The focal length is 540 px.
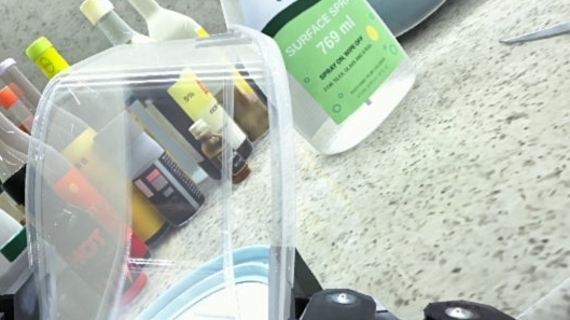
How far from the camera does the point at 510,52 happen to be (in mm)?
377

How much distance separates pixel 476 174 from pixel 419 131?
8.8 cm

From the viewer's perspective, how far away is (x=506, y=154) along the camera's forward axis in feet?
0.92

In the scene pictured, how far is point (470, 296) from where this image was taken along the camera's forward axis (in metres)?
0.22

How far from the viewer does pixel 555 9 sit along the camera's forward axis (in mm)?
386

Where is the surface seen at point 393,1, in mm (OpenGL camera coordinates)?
(98, 150, -536)

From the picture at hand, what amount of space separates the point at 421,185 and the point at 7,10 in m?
0.62

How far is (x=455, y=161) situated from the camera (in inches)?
12.12

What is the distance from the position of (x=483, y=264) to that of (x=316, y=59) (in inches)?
8.33

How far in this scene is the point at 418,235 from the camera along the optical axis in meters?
0.27

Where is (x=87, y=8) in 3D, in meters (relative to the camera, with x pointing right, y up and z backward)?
(-0.215, 0.167, -0.560)

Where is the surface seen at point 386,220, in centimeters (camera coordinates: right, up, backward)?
(5.1, -3.2, -30.3)

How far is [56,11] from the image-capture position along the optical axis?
693mm

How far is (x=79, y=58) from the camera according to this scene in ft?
2.33

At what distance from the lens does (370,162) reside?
381 millimetres
